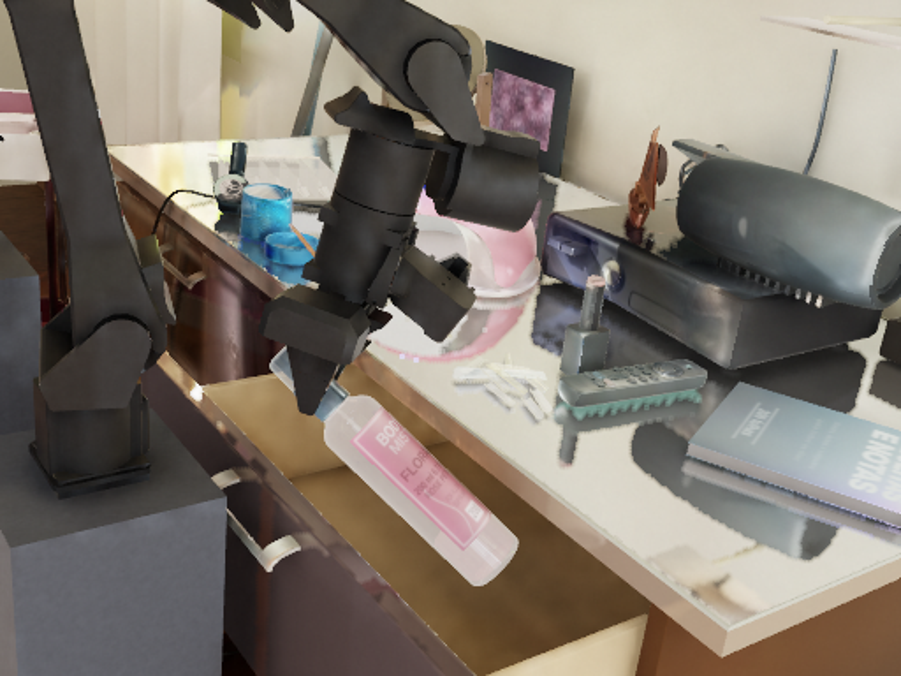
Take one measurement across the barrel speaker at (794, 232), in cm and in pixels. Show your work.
True size ≈ 10.6 cm
Edge pixels: (774, 286), (815, 177)
Apparent size = √((815 − 774)² + (286 − 177)²) = 116 px
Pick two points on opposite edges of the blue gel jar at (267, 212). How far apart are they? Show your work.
True size ≈ 5.5 cm
Edge pixels: (241, 212), (291, 212)
Apparent size = 291 − 241 = 50 px
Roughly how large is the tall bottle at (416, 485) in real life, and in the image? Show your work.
True size ≈ 16.2 cm
Edge pixels: (336, 408), (503, 568)
Apparent size = √((503 − 336)² + (568 − 408)²) = 231 px
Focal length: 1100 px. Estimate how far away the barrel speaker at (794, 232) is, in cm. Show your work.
Depth = focal length × true size ÷ apparent size = 1100 × 10.6 ÷ 116 = 100.5 cm
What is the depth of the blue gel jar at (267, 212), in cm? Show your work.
Depth = focal length × true size ÷ apparent size = 1100 × 5.5 ÷ 50 = 121.0 cm
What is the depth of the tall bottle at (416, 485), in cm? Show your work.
Depth = focal length × true size ÷ apparent size = 1100 × 16.2 ÷ 231 = 77.1 cm
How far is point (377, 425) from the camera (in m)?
0.764
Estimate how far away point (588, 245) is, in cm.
113.6
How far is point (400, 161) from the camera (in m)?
0.700
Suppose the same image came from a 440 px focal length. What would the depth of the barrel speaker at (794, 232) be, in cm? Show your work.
Depth = focal length × true size ÷ apparent size = 440 × 10.6 ÷ 116 = 40.2 cm
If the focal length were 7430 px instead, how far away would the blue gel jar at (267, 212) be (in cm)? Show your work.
Depth = focal length × true size ÷ apparent size = 7430 × 5.5 ÷ 50 = 817.3 cm
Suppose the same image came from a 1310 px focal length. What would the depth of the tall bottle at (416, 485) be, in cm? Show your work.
Depth = focal length × true size ÷ apparent size = 1310 × 16.2 ÷ 231 = 91.9 cm
